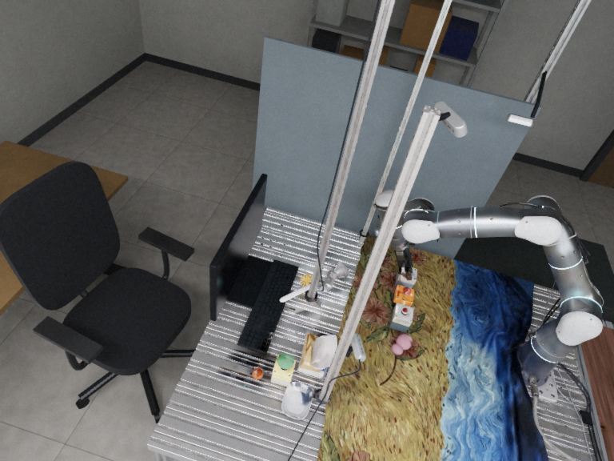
> What's the camera's distance to the point at (275, 413), in centimetres?
The camera is 149 centimeters from the point at (275, 413).
> depth of the monitor at (248, 275)
Answer in centimetres.
It's about 188 centimeters away.
> How far back from the lens is the yellow-topped button box at (277, 377), in centimetres?
Its depth is about 153 centimeters.
> How far back from the lens is the black keyboard at (268, 303), in centimetres?
Somewhere near 177 centimeters.
> What depth would a depth sensor at the camera report for the white dish at (299, 390), in centimetres?
Roughly 155 centimeters from the viewpoint.
> Is the distance from the camera to the grey button box at (402, 317) greater than the distance to the point at (165, 240)?
no
> What is the distance between the camera and the point at (14, 175), in centimetres?
Its depth is about 213 centimeters.
> which is deeper the point at (174, 408) or the point at (585, 381)
The point at (585, 381), it's more distant.
